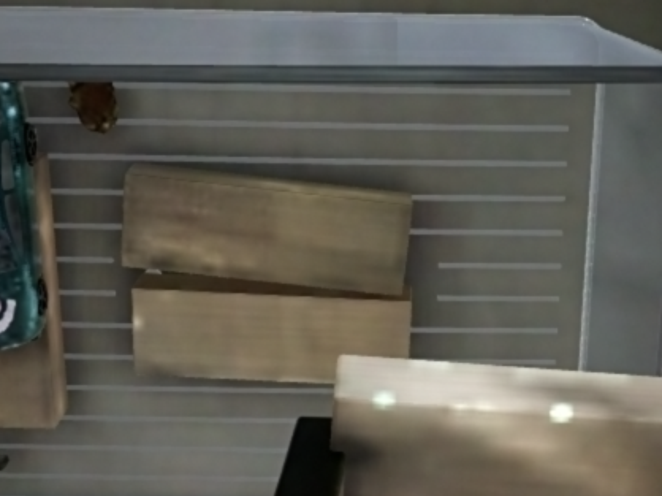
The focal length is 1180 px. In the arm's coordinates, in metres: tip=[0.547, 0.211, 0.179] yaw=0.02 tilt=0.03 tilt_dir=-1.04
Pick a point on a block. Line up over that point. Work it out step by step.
Block: pixel (176, 211)
Spot straight below the gripper: (505, 201)
Error right in the picture ≈ -0.087 m
Error up in the picture ≈ -0.005 m
Picture right, in the arm's axes = (cos(yaw), sin(yaw)) = (cos(0.02), sin(0.02)) = (1.000, 0.020)
Picture up, in the arm's axes = (-sin(yaw), cos(yaw)) = (-0.020, 1.000)
Move = error right * picture right + error up * picture up = -0.087 * (1.000, 0.020) + (-0.005) * (-0.020, 1.000) = (-0.087, -0.007) m
Goal = tip + move = (0.547, 0.211) + (-0.087, -0.007) = (0.460, 0.204) m
Length of the move = sqrt((-0.087)^2 + (-0.007)^2) = 0.087 m
Lined up to begin with (within 0.02 m)? 0.087 >= 0.02, so no
